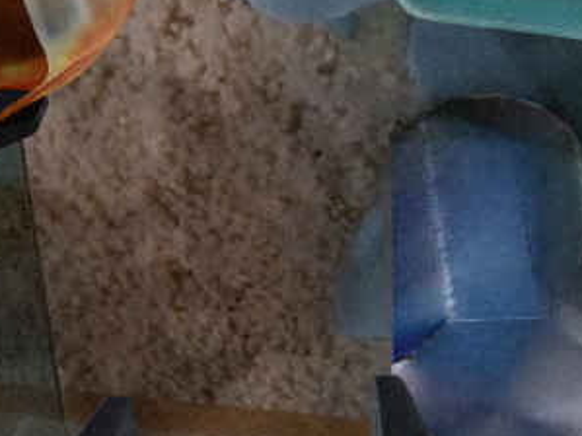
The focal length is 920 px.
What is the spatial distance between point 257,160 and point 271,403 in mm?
126

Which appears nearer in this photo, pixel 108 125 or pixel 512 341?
pixel 512 341

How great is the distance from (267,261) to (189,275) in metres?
0.035

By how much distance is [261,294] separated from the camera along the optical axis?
0.388 meters

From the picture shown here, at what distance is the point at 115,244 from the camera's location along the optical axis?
38.4cm

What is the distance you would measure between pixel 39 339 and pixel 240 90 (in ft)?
0.529

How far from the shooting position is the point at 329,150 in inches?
13.64

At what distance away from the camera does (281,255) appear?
37.6cm

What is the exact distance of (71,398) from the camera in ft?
1.428

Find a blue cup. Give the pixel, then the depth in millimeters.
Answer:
(466, 281), 247 millimeters

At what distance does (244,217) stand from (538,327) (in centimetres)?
16.0

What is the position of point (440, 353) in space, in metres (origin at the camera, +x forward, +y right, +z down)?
(0.242, 0.039, 0.036)

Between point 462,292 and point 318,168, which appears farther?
point 318,168

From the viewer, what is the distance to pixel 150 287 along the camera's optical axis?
393 mm

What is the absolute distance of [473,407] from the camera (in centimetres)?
25.0

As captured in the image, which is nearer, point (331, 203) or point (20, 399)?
point (331, 203)

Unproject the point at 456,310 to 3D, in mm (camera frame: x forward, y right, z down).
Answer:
(239, 43, 24)

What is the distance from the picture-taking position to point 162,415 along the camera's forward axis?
17.05 inches
